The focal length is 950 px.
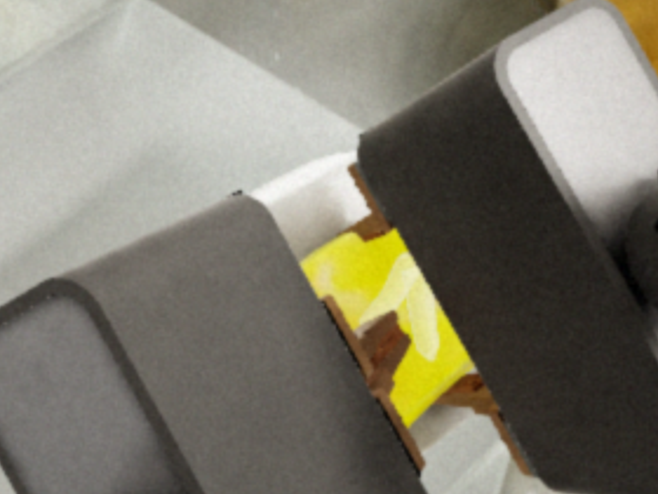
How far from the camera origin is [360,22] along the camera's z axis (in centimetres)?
67.1

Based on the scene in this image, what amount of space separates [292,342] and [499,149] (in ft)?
0.25

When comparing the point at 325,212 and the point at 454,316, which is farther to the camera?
the point at 325,212

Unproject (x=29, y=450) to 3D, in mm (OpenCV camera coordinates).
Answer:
(-67, 46, 212)

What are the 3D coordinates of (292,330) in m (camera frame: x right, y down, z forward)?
(-0.010, 0.022, 0.253)

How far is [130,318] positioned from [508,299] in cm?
13.0

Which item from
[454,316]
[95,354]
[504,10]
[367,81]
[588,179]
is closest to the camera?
[95,354]

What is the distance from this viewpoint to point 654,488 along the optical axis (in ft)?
0.91

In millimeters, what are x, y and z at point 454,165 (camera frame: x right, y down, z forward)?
(36, -23, 275)

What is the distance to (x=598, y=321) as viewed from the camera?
258 mm

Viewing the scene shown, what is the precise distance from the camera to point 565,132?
0.811 ft

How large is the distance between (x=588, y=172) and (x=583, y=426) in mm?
84

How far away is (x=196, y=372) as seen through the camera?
8.31 inches

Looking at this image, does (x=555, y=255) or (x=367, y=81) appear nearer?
(x=555, y=255)

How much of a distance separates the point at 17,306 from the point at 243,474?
6.1cm

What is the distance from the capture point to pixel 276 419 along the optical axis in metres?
0.23

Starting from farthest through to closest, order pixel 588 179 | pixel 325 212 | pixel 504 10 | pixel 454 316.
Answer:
pixel 504 10, pixel 325 212, pixel 454 316, pixel 588 179

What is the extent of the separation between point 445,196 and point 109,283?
0.12 metres

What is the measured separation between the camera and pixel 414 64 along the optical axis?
685mm

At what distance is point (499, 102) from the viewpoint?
24.4cm

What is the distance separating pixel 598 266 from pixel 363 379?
7.3 centimetres

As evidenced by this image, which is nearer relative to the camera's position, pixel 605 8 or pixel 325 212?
pixel 605 8

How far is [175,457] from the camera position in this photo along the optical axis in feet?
0.65
